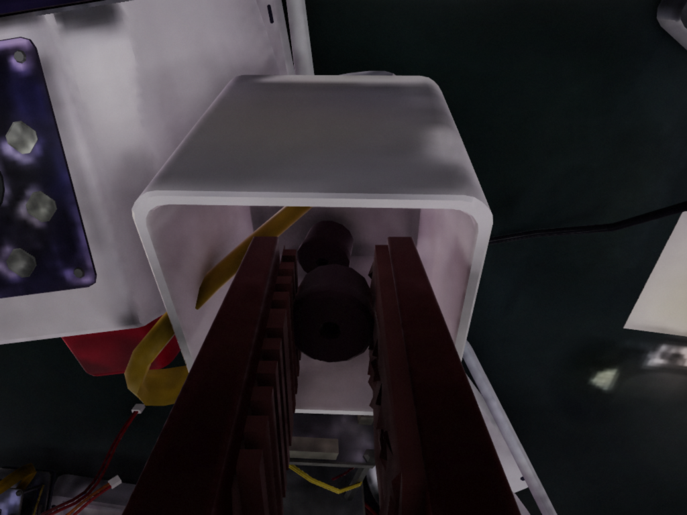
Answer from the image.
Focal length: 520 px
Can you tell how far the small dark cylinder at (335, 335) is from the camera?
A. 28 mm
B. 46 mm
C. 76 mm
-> C. 76 mm
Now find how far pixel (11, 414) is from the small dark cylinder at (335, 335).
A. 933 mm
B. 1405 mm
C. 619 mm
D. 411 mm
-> D. 411 mm
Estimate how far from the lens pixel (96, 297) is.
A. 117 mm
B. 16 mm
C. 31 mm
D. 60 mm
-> A. 117 mm
